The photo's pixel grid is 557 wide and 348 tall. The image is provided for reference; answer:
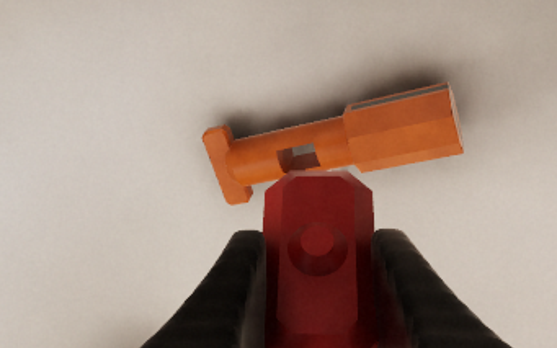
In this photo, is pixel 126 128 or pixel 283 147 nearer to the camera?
pixel 283 147

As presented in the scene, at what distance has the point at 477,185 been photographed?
19.5cm

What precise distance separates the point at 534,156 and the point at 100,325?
0.17m

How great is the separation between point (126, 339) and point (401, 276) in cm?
17.6

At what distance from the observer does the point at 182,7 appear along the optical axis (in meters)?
0.19

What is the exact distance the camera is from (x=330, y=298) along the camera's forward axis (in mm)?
113

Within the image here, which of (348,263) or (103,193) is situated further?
(103,193)

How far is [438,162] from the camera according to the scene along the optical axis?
7.66 inches

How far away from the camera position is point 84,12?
19.7 cm

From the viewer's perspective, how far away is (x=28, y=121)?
0.715 feet

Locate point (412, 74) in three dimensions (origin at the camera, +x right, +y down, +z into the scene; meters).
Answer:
(0.040, -0.029, 0.185)

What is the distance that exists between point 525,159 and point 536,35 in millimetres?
38

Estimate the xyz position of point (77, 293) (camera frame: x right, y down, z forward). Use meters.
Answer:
(-0.076, 0.045, 0.245)

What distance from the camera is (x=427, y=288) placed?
95 mm

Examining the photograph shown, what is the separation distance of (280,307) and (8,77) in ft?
0.48

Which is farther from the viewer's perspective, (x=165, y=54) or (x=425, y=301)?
(x=165, y=54)

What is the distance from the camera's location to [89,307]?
247 millimetres
